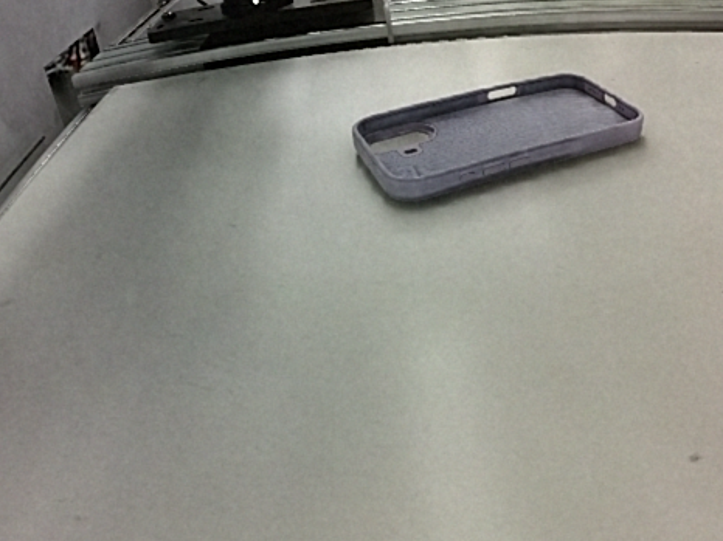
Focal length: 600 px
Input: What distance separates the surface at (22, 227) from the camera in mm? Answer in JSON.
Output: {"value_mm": 309}
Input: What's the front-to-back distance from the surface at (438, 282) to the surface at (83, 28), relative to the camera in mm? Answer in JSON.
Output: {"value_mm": 304}
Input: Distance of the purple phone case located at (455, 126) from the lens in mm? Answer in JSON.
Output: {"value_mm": 321}
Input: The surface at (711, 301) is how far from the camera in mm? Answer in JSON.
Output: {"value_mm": 200}
